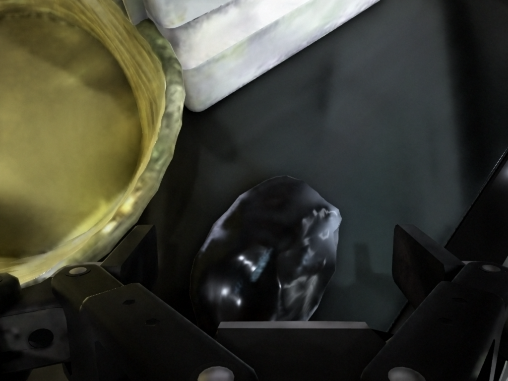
Seen from the wrist camera, the point at (230,77) sits off the gripper axis vertically, at 6.5 cm up.
Seen from the wrist camera, the point at (106,120) sits off the gripper axis vertically, at 4.2 cm up.
Along where the gripper points, the separation between its tips and the point at (384,227) is 4.0 cm.
The camera is separated from the point at (106,120) by 21.1 cm.
Only counting the approach direction, the point at (230,77) is forward of the fingertip plane by 6.8 cm.
The lateral offset of the point at (230,77) from the gripper fingertips is 2.0 cm left.
